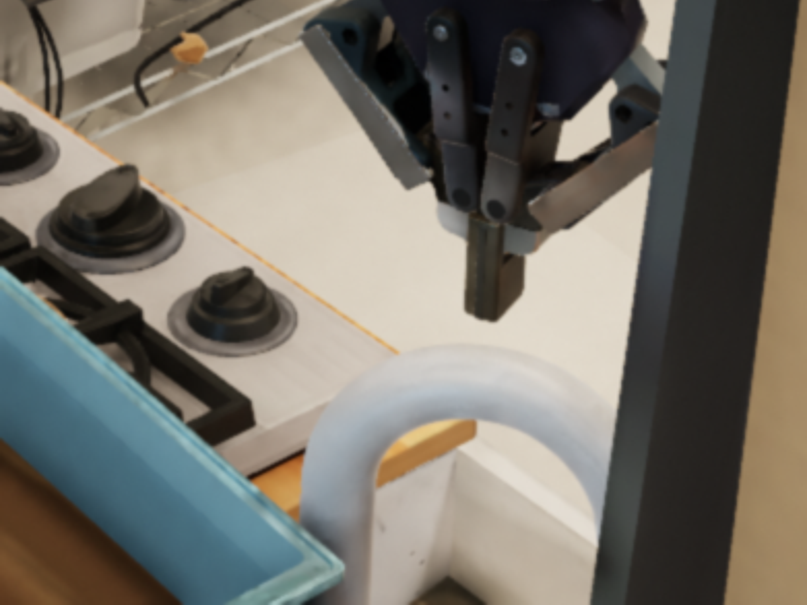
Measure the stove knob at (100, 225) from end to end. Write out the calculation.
Real span ≈ 4.4 cm
Edge pixels: (62, 246), (154, 196)
Span in the image = √((154 - 62)² + (246 - 196)²) = 105 px
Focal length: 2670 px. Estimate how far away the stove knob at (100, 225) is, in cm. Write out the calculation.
Distance from the camera = focal length × real span / span in the image = 2670 × 4.4 / 105 = 111.9 cm
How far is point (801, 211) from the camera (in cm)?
48.0
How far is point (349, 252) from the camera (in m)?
2.17
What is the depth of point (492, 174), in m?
0.80
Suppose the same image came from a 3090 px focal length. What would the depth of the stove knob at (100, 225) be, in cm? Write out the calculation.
Distance from the camera = focal length × real span / span in the image = 3090 × 4.4 / 105 = 129.5 cm
